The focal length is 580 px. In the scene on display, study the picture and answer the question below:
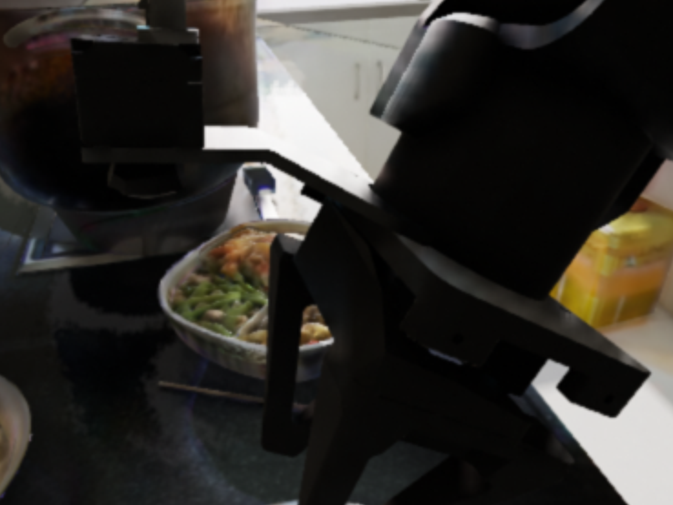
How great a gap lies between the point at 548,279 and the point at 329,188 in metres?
0.060

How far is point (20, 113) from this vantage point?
457mm

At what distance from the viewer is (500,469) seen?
0.446 feet

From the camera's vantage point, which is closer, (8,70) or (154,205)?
(8,70)

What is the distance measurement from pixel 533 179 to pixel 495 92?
0.84 inches

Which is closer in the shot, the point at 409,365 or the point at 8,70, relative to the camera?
the point at 409,365

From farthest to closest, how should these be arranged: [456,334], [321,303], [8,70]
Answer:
[8,70] > [321,303] > [456,334]

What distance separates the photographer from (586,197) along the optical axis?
13.6 cm

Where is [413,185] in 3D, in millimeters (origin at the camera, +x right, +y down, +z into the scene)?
(19, -16, 143)

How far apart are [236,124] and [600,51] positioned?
1.513 feet

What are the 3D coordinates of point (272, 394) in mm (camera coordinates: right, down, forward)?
(-22, 50, 199)

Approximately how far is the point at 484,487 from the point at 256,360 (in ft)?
0.871

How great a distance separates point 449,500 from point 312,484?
0.123 feet

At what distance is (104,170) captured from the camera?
18.95 inches

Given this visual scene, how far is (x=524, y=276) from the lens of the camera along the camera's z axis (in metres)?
0.140

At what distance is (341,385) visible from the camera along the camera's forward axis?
120mm

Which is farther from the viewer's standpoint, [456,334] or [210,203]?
[210,203]

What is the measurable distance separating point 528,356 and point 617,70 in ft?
0.246

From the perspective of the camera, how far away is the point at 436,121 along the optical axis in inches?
5.46

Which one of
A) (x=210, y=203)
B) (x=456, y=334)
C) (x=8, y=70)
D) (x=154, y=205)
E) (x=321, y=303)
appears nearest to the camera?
(x=456, y=334)

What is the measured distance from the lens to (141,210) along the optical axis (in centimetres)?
53.9

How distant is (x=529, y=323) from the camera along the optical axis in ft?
0.379

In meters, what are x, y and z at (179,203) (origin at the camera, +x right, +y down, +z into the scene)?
(-0.151, -0.046, 0.552)
